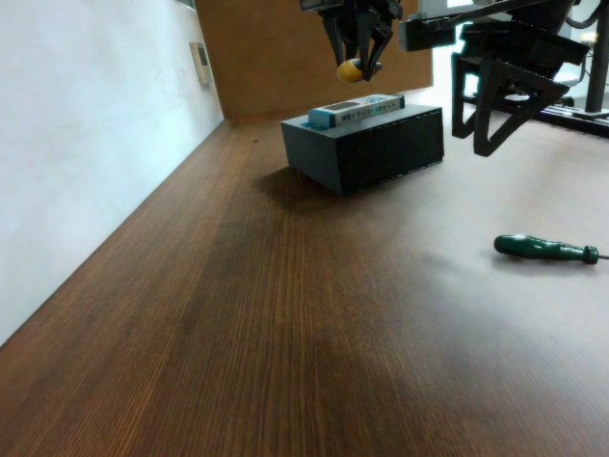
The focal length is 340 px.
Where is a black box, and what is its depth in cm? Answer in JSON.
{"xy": [392, 136], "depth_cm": 48.0}
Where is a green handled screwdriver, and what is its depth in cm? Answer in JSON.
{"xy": [520, 243], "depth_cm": 28.3}
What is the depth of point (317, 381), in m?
0.209
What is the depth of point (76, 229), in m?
0.389
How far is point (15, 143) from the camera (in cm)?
32.6
